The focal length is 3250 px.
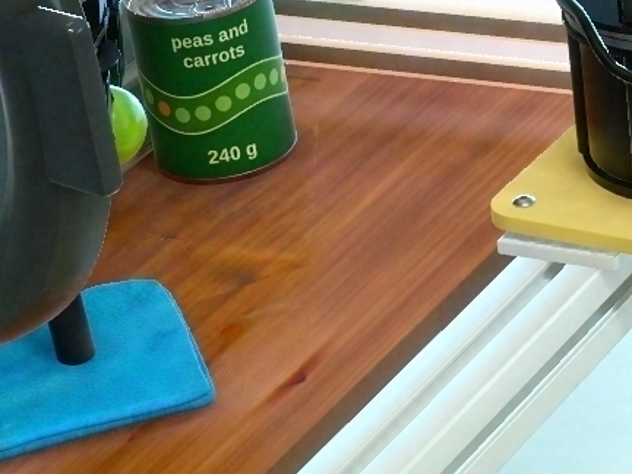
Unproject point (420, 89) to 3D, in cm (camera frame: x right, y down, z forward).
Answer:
(4.8, -6.8, 149.9)

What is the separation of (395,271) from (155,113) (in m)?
0.157

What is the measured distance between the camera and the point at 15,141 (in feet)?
3.377

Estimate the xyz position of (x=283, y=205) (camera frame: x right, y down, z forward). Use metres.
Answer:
(-0.014, -0.014, 1.417)

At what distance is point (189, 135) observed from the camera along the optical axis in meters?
1.436

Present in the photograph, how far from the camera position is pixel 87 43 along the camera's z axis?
99.1 centimetres

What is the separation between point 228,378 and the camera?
1.291 meters

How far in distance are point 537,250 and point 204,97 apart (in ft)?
0.748

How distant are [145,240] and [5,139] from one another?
1.190 ft

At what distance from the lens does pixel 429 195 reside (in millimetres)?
1404

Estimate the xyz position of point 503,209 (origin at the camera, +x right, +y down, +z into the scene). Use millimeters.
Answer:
(73, -11, 1263)

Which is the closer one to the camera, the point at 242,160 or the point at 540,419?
the point at 540,419

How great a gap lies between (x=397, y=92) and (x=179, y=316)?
21.9 cm

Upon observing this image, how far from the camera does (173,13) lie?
1.424 meters

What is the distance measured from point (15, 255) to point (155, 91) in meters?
0.384

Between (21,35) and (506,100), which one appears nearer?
(21,35)

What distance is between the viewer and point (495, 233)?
53.67 inches

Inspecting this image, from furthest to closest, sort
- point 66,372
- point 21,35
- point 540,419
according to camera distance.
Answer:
point 66,372, point 540,419, point 21,35

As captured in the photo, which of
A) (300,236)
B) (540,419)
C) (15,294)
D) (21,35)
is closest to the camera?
(21,35)

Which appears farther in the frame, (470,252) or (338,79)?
(338,79)

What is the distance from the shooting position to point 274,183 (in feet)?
4.716

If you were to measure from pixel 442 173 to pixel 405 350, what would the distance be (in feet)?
0.467

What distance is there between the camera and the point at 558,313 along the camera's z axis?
4.001ft
